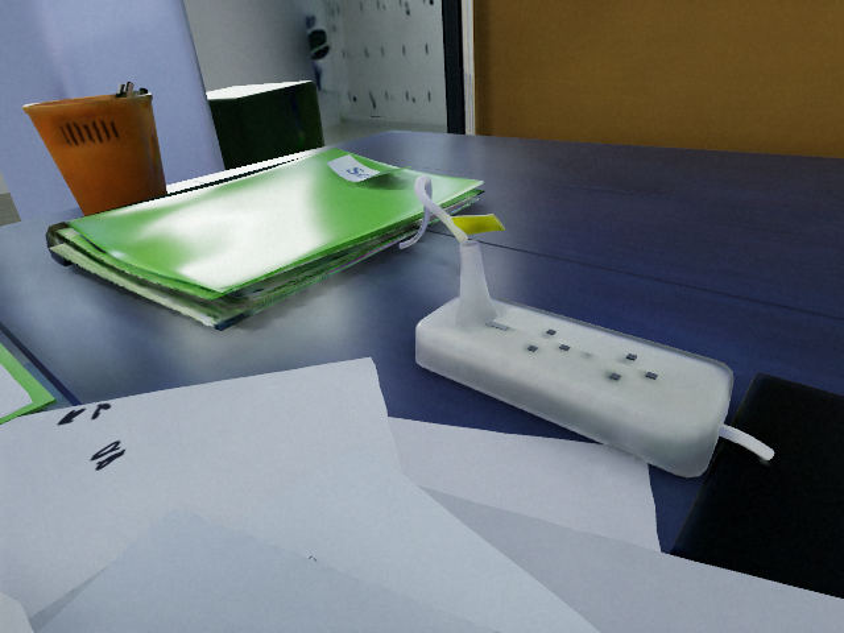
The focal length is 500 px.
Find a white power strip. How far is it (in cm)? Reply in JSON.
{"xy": [576, 385], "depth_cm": 21.4}
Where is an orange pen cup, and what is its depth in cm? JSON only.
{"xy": [86, 154], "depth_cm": 50.2}
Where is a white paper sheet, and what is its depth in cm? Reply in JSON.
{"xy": [414, 547], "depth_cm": 17.3}
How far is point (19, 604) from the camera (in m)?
0.11
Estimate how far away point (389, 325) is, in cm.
31.4
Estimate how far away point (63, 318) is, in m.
0.35
